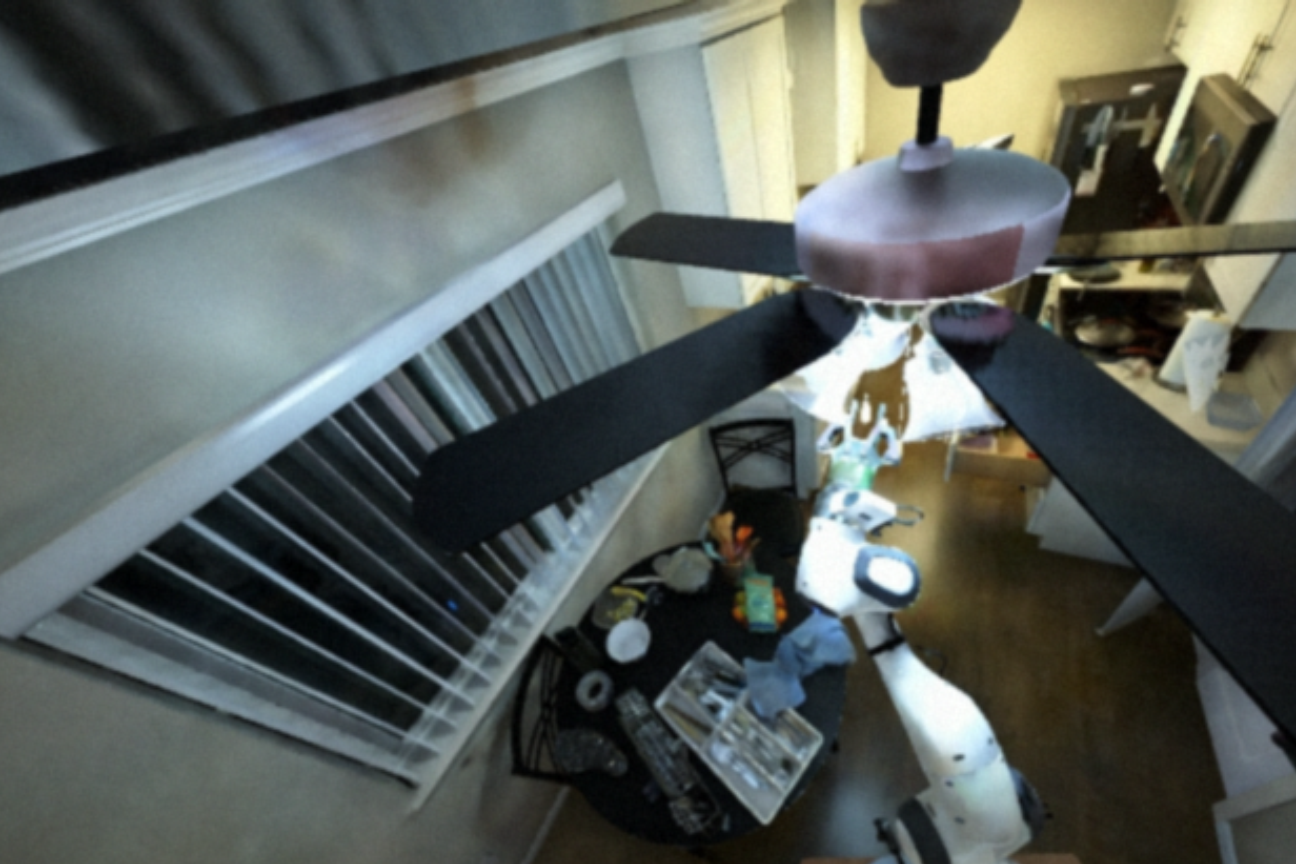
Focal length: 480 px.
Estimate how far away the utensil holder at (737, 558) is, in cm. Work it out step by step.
Real span ≈ 26.3 cm
Edges: (711, 518), (751, 571)
Span in pixels = √((751 - 711)² + (571 - 518)²) = 66 px
Distance = focal length · real span / span in pixels = 480 · 26.3 / 66 = 191.3 cm
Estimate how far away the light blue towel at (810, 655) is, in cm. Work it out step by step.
Real span ≈ 41.0 cm
Edges: (751, 696), (847, 631)
Span in pixels = √((847 - 751)² + (696 - 631)²) = 116 px
Distance = focal length · real span / span in pixels = 480 · 41.0 / 116 = 169.7 cm
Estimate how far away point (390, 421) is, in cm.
134.5
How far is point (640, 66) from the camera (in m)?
1.742
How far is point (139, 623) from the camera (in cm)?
95.7
